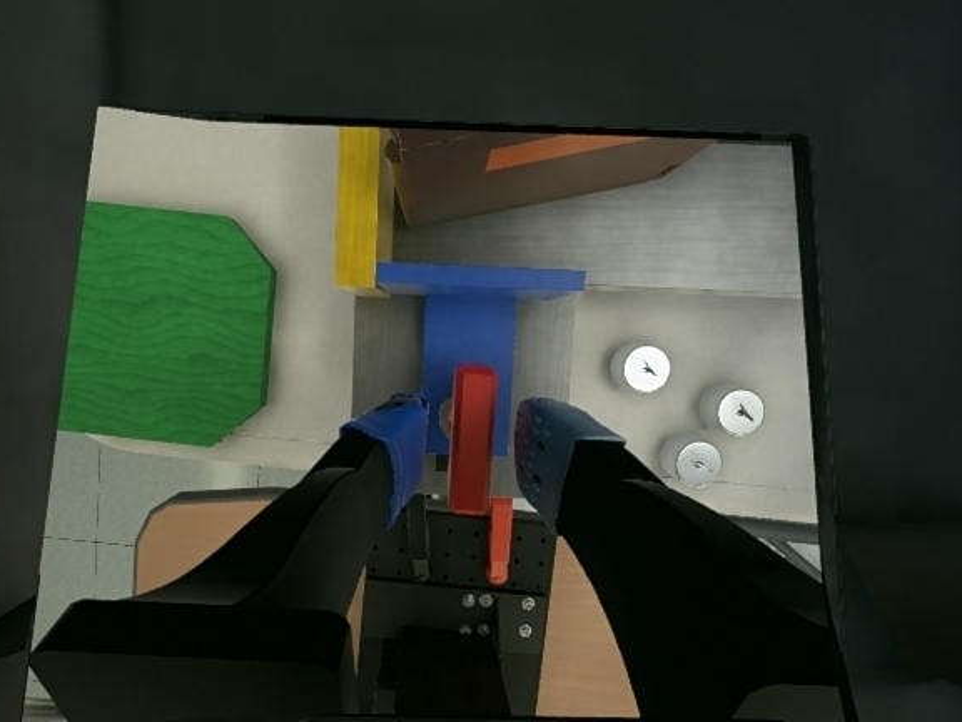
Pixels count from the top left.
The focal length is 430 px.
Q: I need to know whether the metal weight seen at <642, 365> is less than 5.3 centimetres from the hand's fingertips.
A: Nope
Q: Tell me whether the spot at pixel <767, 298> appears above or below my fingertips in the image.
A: Above
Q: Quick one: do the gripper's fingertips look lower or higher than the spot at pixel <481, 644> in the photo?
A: Higher
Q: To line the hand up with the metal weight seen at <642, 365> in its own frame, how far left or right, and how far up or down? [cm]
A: 9.1 centimetres to the right / 2.5 centimetres down
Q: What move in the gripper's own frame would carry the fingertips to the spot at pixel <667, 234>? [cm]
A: 7.7 centimetres to the right / 4.2 centimetres up / 6.1 centimetres forward
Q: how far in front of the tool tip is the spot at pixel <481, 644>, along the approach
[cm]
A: Approx. 13.3 centimetres
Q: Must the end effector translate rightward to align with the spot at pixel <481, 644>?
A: Yep
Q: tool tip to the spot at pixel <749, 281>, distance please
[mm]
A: Approx. 124 millimetres
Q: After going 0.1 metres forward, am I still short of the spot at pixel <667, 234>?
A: Nope
